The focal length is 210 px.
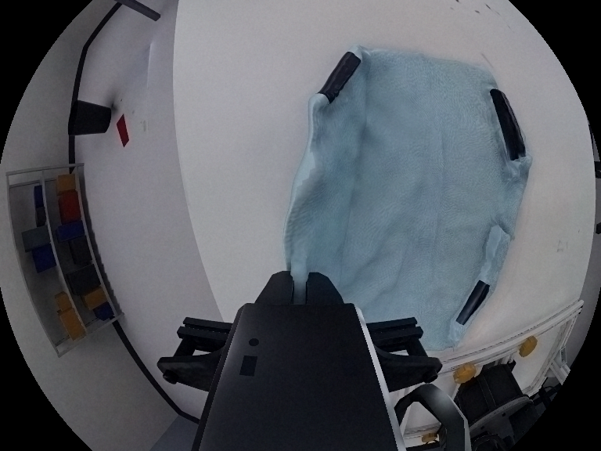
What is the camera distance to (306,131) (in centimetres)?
16.8

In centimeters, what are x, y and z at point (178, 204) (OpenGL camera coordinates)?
(-73.3, 12.4, -111.6)

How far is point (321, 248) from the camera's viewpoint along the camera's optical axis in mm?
130

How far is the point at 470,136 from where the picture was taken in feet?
0.423

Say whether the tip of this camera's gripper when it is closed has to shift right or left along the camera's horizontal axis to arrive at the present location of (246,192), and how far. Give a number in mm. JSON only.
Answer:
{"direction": "left", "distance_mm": 51}

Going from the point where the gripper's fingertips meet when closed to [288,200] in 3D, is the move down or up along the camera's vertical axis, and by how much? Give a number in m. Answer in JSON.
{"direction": "up", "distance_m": 0.056}

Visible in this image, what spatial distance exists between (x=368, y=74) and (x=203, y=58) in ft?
0.615

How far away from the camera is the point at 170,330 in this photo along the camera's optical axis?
1.455 meters

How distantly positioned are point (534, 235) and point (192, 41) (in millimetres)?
463

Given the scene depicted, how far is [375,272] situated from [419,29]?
239 millimetres

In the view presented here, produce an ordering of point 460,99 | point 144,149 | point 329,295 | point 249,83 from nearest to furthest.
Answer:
1. point 329,295
2. point 460,99
3. point 249,83
4. point 144,149

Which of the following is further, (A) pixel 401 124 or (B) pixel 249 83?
(B) pixel 249 83

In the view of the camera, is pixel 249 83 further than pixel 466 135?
Yes

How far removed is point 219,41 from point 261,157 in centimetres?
16.1

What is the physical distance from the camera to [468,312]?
0.147 metres

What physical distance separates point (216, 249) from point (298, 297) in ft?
0.489

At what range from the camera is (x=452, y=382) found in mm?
183

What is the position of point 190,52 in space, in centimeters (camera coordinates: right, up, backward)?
(-13.6, 21.5, -17.4)

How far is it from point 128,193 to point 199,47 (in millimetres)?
1607

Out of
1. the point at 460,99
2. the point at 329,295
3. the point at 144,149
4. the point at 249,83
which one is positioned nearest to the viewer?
the point at 329,295

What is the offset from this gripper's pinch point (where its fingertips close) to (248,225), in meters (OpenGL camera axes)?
(-0.050, 0.034, -0.086)

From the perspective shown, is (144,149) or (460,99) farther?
(144,149)

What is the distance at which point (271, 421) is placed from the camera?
0.062 ft

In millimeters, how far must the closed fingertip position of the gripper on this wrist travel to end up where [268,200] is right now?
99

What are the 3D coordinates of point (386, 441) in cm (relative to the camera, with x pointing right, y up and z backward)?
(1.1, -2.7, -1.5)

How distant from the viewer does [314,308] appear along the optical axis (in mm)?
43

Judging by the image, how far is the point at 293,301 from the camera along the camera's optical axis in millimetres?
83
